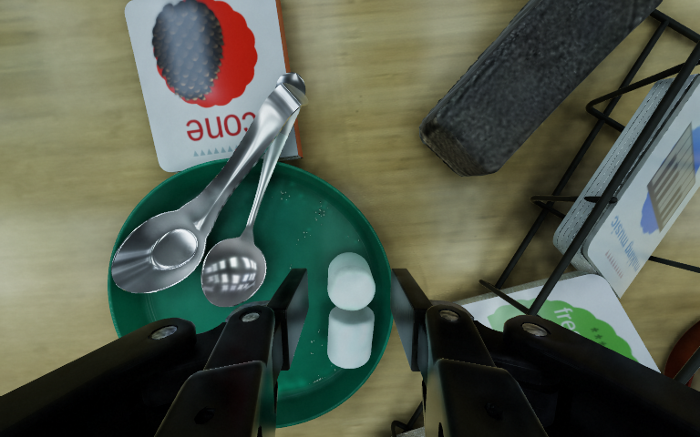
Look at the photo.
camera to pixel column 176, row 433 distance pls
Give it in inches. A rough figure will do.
Roughly 1 inch.
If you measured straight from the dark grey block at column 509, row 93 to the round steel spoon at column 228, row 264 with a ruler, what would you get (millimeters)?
Approximately 200 millimeters.
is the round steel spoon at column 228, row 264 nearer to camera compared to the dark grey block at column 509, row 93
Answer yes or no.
no
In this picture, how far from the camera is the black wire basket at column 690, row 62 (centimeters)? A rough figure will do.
The depth is 9 centimeters.
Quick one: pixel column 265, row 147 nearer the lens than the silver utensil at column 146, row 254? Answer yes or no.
yes
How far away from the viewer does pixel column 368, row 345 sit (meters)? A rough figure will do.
I'd estimate 0.14 meters.
